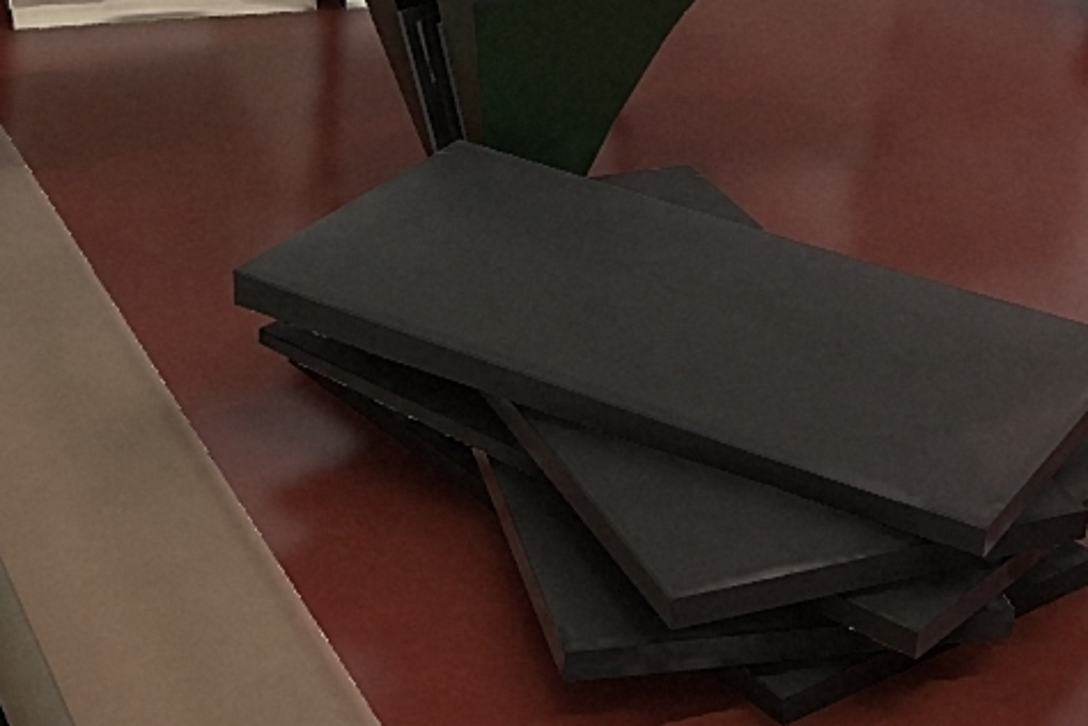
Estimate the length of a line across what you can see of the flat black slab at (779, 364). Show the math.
Physical size: about 17.3 cm
Edge pixels: (307, 227), (1071, 450)
Size in pixels = sqrt((1071 - 307)^2 + (450 - 227)^2) = 796 px
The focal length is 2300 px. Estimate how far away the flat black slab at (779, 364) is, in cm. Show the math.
Depth = focal length * physical size / size in pixels = 2300 * 17.3 / 796 = 50.0 cm
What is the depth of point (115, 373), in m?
0.536
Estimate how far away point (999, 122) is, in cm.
70.7
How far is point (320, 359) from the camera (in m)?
0.503
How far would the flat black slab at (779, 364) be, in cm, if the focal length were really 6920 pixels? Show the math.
Depth = focal length * physical size / size in pixels = 6920 * 17.3 / 796 = 150.4 cm
